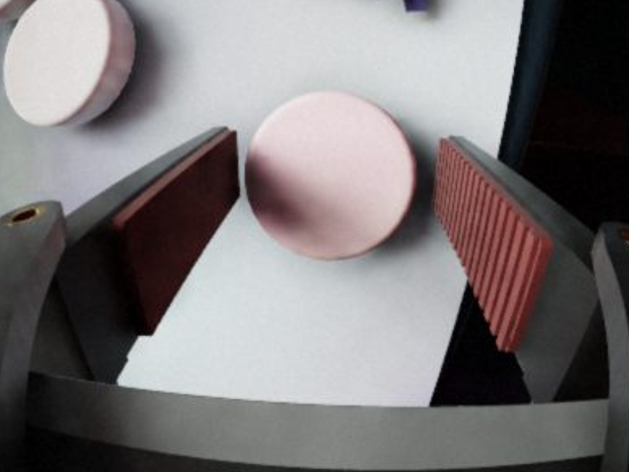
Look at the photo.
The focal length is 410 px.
Input: How far does the spot at (592, 72) sit from the spot at (568, 88)? Measure in centimeters. Roughly is fine.
Output: 8 centimeters.
Input: Is the spot at (106, 20) nearer the camera than the spot at (568, 88), or is it the reverse?
Output: The spot at (106, 20).
Input: For this image, determine the depth of the spot at (592, 72). Measure in centimeters. Roughly is fine.
Output: 73 centimeters.
